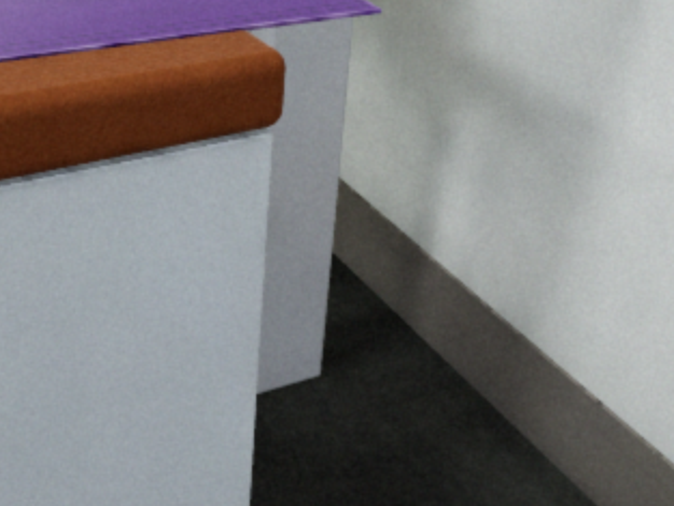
Q: Which is closer: the point at <91, 89>, the point at <274, 302>?
A: the point at <91, 89>
Q: What's the camera-distance offset of the point at <438, 328> beyond the point at <604, 360>, in cm?
A: 19.5 cm
Q: How far from the camera would you say the point at <416, 341> is, in cm?
A: 125.9 cm
Q: Give me the range from the camera to the point at <332, 44>. Use cm.
A: 100.1 cm
Q: Guess how far the point at <524, 209> is from the lens. Use cm.
A: 107.7 cm
